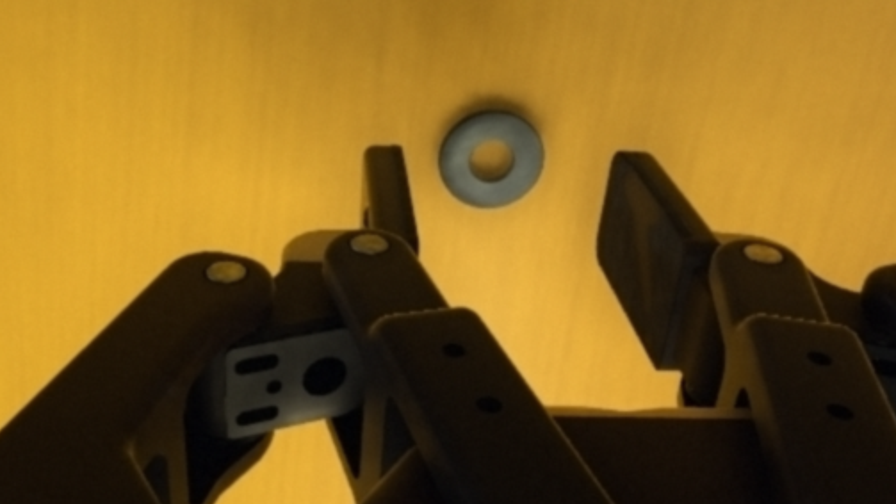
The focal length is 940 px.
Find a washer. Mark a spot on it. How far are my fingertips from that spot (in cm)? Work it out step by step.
Where the fingertips would meet: at (500, 194), depth ≈ 17.1 cm
Washer: at (526, 157), depth ≈ 18.1 cm
Ahead = object depth − fingertip depth = 18.1 − 17.1 = 1.0 cm
Right of the fingertips ≈ 0.7 cm
Down from the fingertips ≈ -0.8 cm
Total distance = √(ahead² + right² + down²) = √(1.0² + 0.7² + (-0.8)²) = 1.5 cm
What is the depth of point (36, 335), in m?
0.199
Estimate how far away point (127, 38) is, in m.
0.171
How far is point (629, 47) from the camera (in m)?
0.175
